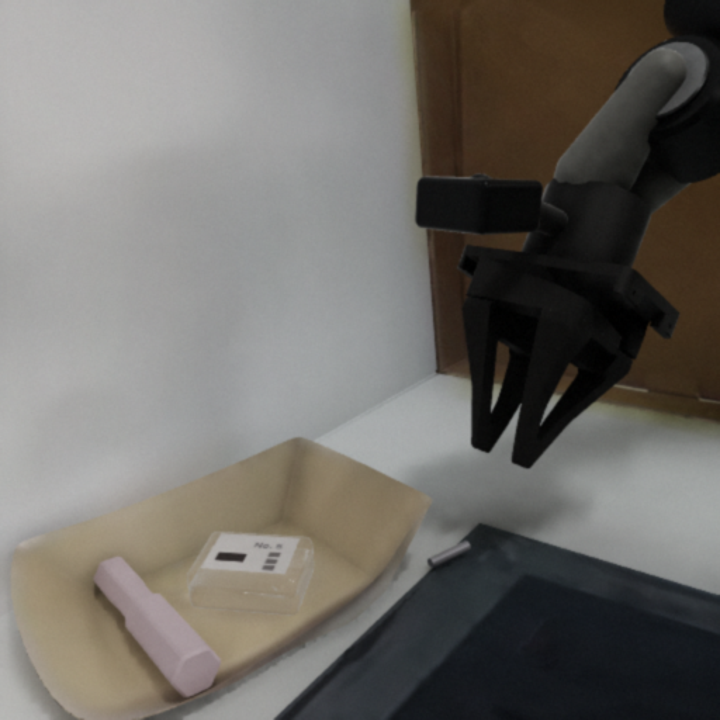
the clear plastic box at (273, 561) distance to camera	362 mm
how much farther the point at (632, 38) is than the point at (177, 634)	234 mm
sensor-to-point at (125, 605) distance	350 mm
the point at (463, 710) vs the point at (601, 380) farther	The point at (601, 380)
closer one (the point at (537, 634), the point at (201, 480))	The point at (537, 634)
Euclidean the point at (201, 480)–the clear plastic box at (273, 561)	86 mm
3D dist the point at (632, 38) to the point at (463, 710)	487 mm
